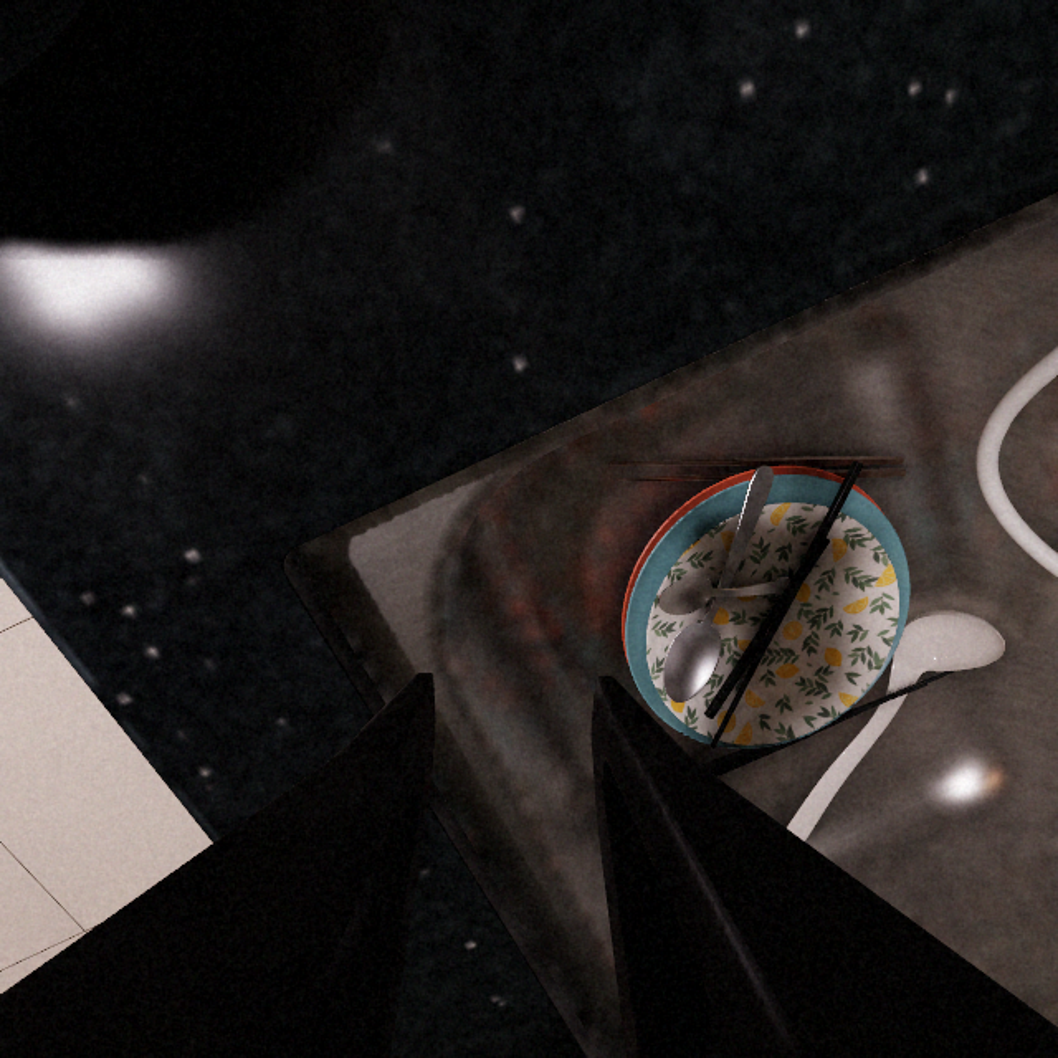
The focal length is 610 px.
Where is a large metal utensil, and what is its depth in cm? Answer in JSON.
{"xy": [695, 645], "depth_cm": 46.5}
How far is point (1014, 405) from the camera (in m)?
0.333
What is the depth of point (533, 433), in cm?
19.4
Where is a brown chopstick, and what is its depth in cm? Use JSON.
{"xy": [820, 463], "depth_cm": 45.6}
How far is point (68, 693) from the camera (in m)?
1.082
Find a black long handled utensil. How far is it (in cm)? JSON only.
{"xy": [852, 470], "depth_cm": 42.7}
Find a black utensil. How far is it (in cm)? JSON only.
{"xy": [754, 643], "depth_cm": 46.3}
